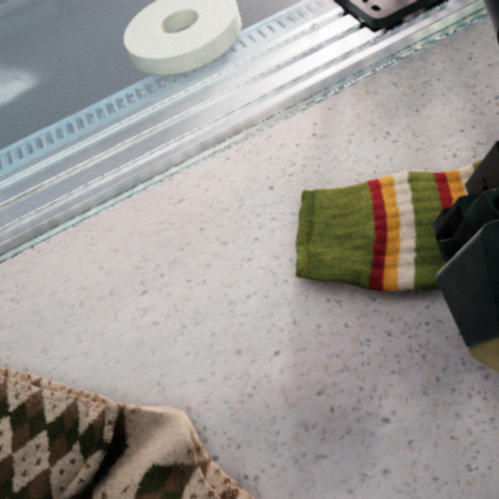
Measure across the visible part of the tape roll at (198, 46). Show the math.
Real size ≈ 12.0 cm
Opposite edges: (123, 37), (236, 37)
Size in pixels = 236 - 123 = 113 px
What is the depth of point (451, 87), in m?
0.42
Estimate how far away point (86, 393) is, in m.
0.34
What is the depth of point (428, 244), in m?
0.33
